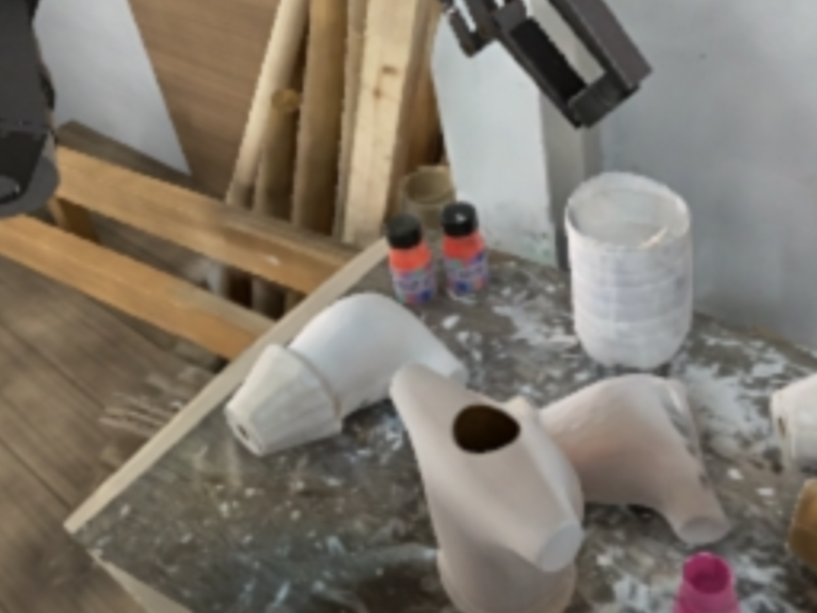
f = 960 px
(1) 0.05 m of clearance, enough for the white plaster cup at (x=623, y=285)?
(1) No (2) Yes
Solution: 1
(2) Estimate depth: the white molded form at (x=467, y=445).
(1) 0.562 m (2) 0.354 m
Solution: 1
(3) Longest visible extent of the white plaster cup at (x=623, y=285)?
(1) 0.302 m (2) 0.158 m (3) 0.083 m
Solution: 2
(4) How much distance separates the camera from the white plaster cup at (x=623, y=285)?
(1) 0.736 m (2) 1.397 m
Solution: 1
